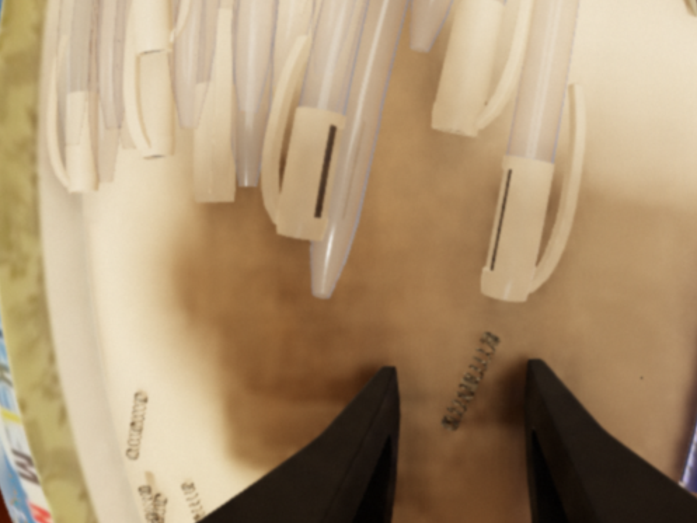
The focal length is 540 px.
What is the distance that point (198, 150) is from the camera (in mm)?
121

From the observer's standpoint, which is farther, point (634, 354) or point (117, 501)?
point (117, 501)

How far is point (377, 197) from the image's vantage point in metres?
0.116

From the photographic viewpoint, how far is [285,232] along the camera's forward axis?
0.339ft

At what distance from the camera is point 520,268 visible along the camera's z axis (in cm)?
9.8

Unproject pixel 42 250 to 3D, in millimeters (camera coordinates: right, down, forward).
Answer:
(-87, -1, 135)

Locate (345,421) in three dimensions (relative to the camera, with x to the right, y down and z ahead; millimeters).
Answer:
(-1, 26, 87)

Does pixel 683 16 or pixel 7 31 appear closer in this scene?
pixel 683 16

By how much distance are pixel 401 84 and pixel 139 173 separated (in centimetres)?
7.7

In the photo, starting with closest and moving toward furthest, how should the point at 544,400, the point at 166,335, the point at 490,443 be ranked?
the point at 544,400 < the point at 490,443 < the point at 166,335

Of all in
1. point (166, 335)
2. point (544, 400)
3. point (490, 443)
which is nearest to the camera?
point (544, 400)

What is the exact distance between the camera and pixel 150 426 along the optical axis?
0.490 ft

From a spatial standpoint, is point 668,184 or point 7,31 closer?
point 668,184

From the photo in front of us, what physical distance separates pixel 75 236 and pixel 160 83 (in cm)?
5.4

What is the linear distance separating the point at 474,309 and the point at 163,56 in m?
0.098

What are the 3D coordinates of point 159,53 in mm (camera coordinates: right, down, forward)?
(-49, -50, 122)

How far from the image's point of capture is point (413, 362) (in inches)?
4.64

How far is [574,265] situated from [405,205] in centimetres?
3.8

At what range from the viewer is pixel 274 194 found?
0.355 feet

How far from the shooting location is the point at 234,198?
0.129 meters

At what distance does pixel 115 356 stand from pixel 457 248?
0.107 meters

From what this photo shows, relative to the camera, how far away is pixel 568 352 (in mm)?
106

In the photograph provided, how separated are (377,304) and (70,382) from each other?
0.095 metres
